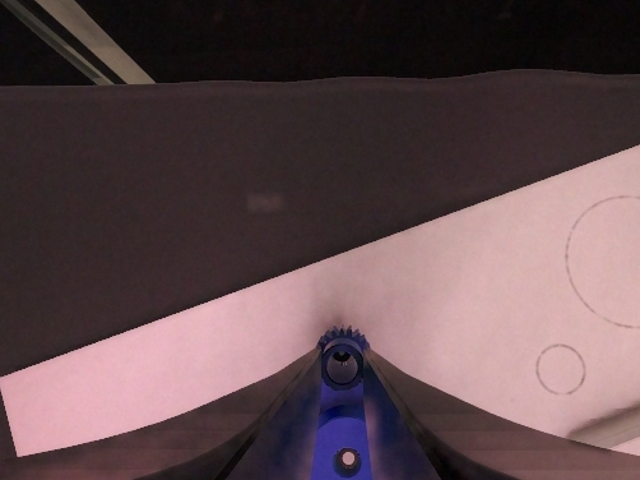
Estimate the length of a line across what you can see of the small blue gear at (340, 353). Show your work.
Actual size ≈ 2.5 cm
Opposite edges: (332, 389), (348, 326)
Size in pixels = √((348 − 332)² + (389 − 326)²) = 65 px
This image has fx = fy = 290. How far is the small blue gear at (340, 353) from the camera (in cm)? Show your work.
Distance from the camera = focal length × actual size ÷ size in pixels = 290 × 2.5 ÷ 65 = 11.2 cm
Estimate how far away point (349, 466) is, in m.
0.110
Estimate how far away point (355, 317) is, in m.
0.133
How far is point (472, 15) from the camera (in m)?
0.634
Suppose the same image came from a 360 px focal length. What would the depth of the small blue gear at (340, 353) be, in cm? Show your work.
Distance from the camera = focal length × actual size ÷ size in pixels = 360 × 2.5 ÷ 65 = 13.8 cm
